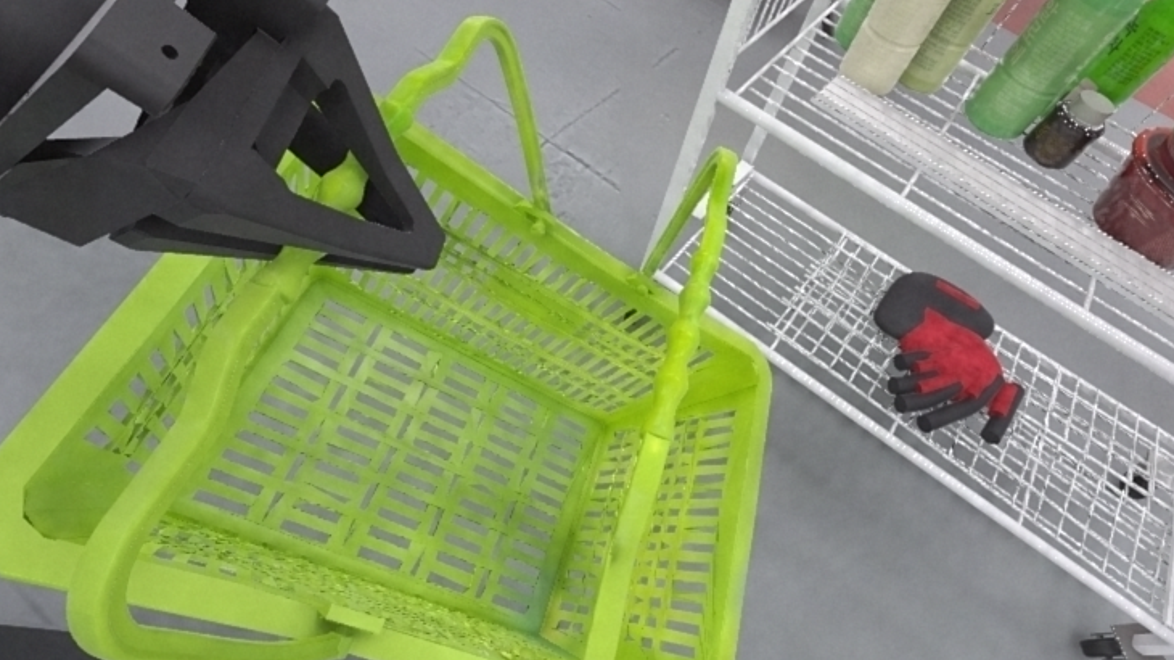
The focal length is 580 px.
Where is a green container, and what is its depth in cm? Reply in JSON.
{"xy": [1112, 4], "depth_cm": 43.1}
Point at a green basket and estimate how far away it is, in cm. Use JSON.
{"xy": [84, 519], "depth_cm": 23.9}
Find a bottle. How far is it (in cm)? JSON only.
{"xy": [878, 70], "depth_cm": 51.2}
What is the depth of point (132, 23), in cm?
9.7
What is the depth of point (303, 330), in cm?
42.7
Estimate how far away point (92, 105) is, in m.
0.827
